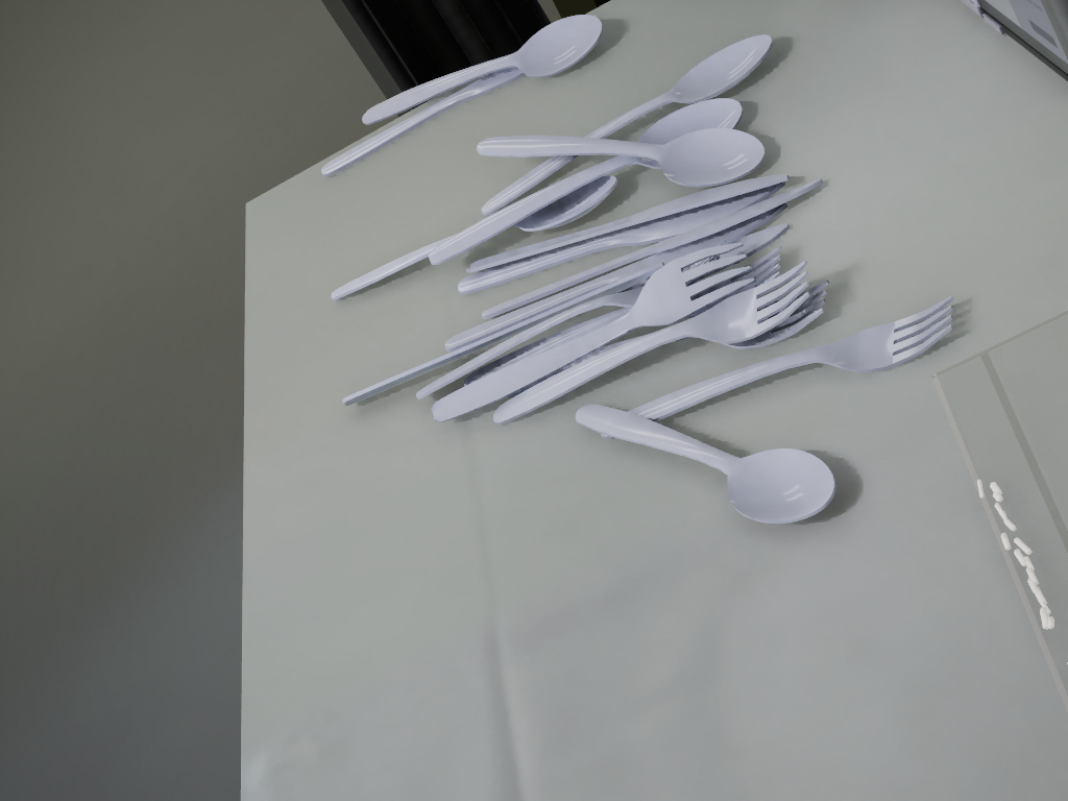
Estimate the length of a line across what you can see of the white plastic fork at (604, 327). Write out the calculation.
Actual size ≈ 14.5 cm
Endpoints: (433, 417), (745, 254)
Apparent size = √((745 - 433)² + (417 - 254)²) = 352 px
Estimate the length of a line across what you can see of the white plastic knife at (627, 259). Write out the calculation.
Actual size ≈ 15.3 cm
Endpoints: (482, 317), (819, 185)
Apparent size = √((819 - 482)² + (317 - 185)²) = 362 px
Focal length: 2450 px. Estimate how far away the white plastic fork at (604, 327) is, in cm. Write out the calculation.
Distance = focal length · actual size / apparent size = 2450 · 14.5 / 352 = 100.9 cm
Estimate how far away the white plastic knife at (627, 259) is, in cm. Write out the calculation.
Distance = focal length · actual size / apparent size = 2450 · 15.3 / 362 = 103.5 cm
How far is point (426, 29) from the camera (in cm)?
148.8
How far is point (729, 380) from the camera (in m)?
0.91
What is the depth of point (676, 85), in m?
1.09
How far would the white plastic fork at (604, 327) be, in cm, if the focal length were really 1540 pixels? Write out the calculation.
Distance = focal length · actual size / apparent size = 1540 · 14.5 / 352 = 63.4 cm
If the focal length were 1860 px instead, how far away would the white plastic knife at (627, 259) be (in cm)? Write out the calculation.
Distance = focal length · actual size / apparent size = 1860 · 15.3 / 362 = 78.6 cm
